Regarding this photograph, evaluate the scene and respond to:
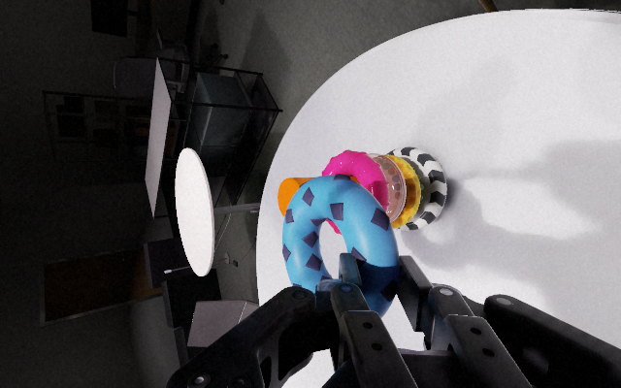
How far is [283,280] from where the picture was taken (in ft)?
2.293

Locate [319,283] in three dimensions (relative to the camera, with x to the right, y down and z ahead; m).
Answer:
(0.004, 0.039, 0.134)

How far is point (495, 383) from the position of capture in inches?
2.77

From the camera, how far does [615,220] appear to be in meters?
0.247

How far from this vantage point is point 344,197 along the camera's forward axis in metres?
0.166

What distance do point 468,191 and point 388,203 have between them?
0.359 feet

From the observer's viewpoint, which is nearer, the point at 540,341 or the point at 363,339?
the point at 363,339

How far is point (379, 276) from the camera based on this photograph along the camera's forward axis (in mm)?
152

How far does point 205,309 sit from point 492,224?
71.08 inches

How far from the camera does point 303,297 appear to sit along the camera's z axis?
113mm

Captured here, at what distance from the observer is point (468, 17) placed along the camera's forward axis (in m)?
0.323

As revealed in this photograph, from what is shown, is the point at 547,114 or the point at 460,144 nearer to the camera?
the point at 547,114

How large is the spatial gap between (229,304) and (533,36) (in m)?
1.833

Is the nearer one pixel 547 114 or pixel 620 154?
pixel 620 154

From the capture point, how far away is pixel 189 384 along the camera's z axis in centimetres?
7.2

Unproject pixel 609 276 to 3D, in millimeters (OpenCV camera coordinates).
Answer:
(247, 68, 253)

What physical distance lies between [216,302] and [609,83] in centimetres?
185.9
